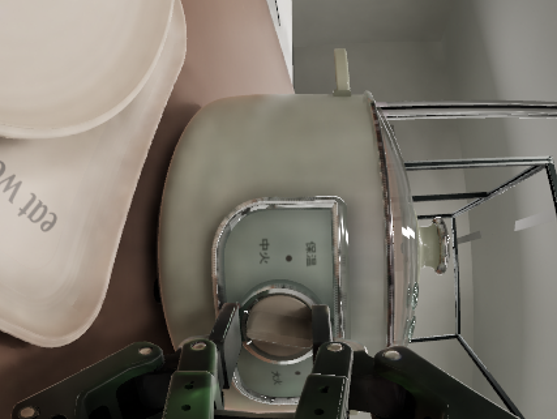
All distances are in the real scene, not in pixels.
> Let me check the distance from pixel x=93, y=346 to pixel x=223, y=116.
146 millimetres
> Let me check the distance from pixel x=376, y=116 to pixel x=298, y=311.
113 millimetres
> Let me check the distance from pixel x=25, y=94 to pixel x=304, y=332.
144 millimetres
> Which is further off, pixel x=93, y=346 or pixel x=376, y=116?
pixel x=376, y=116
